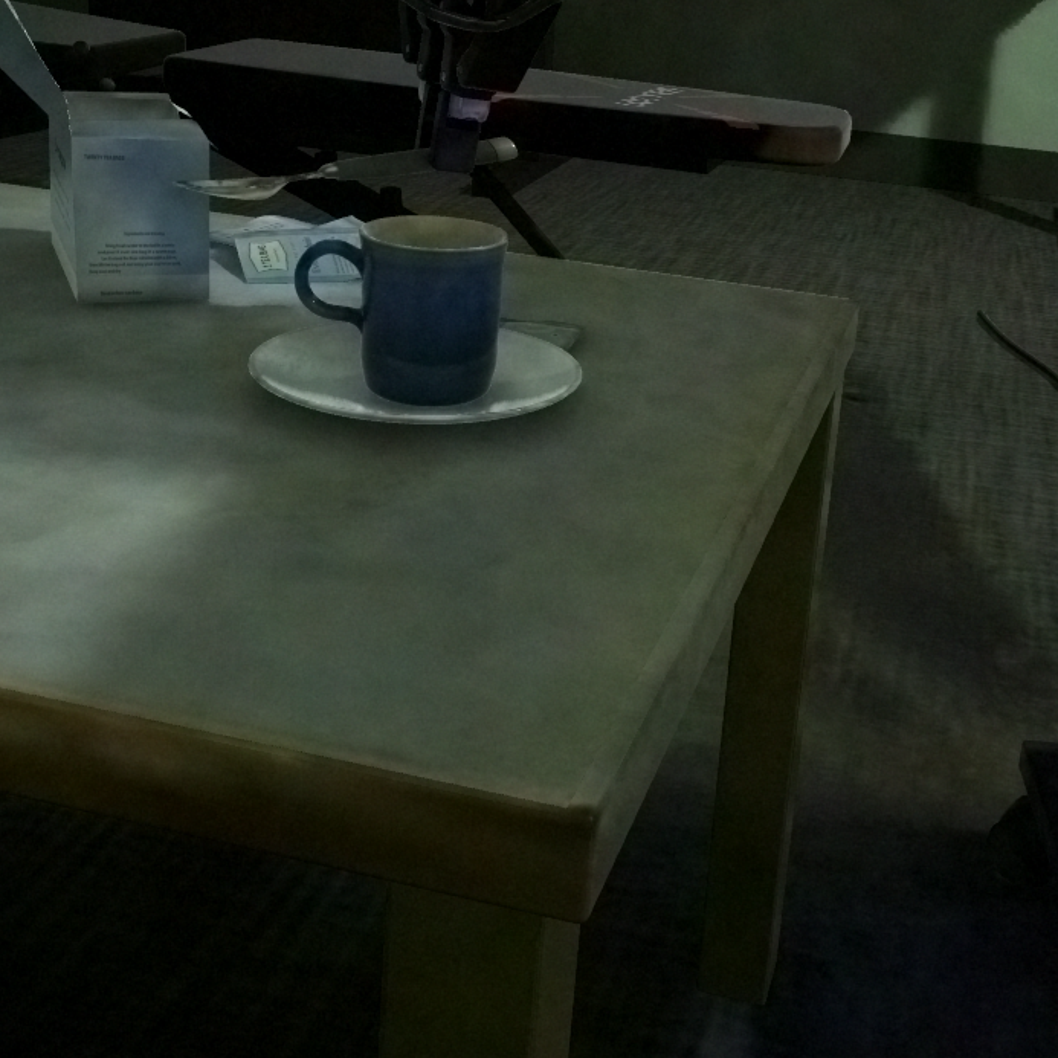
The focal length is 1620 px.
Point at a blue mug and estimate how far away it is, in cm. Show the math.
Pixel: (448, 301)
Edges: (299, 298), (498, 318)
Apparent size = √((498 − 299)² + (318 − 298)²) = 200 px
Actual size ≈ 8.2 cm
Distance from the camera = focal length × actual size ÷ apparent size = 1620 × 8.2 ÷ 200 = 66.4 cm
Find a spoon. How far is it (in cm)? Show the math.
Pixel: (371, 165)
Edges: (203, 192), (427, 162)
Apparent size = √((427 − 203)² + (192 − 162)²) = 226 px
Actual size ≈ 10.6 cm
Distance from the camera = focal length × actual size ÷ apparent size = 1620 × 10.6 ÷ 226 = 76.0 cm
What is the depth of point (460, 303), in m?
0.654
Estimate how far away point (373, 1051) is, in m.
0.936
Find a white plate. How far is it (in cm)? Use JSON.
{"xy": [524, 368], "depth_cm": 71.8}
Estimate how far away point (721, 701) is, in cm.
136.3
